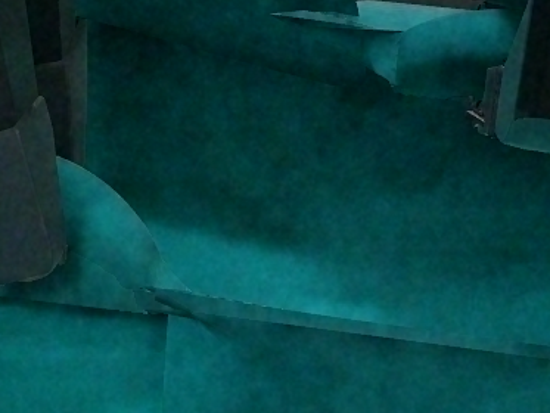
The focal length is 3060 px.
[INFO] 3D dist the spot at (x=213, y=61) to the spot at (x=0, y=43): 14.0 centimeters.
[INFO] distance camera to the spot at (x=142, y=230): 47.9 centimeters.
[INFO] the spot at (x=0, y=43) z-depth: 44.1 centimeters.
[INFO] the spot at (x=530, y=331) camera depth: 53.4 centimeters.
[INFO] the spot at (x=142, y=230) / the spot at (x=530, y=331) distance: 8.8 centimeters.
